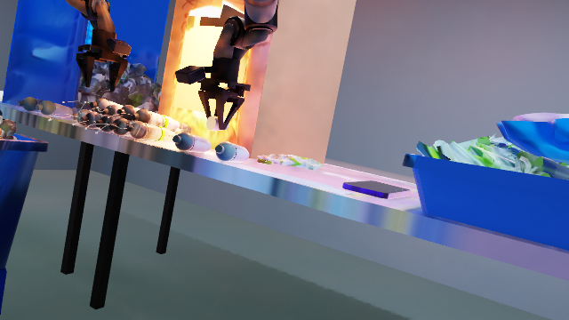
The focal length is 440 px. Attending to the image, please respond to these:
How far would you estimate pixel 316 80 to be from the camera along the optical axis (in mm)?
1169

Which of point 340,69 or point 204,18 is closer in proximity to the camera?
point 204,18

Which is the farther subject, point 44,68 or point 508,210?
point 44,68

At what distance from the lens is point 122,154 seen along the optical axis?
1.66 m

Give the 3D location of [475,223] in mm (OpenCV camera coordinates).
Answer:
(254, 85, 591)

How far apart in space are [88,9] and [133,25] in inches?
22.09

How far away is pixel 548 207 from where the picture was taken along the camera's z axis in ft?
1.74

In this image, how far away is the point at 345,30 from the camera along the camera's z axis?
1.25 metres

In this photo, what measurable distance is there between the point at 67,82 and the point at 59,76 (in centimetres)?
3.1

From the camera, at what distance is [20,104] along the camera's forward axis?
43.03 inches

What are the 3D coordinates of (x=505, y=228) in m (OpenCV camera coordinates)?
(0.285, 0.089, 0.571)

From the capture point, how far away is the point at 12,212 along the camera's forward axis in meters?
0.96

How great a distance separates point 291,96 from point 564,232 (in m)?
0.68

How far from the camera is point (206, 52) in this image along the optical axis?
123.5cm

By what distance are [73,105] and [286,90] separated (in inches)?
23.89

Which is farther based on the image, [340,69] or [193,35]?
[340,69]

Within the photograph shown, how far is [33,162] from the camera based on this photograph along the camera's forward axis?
968 mm
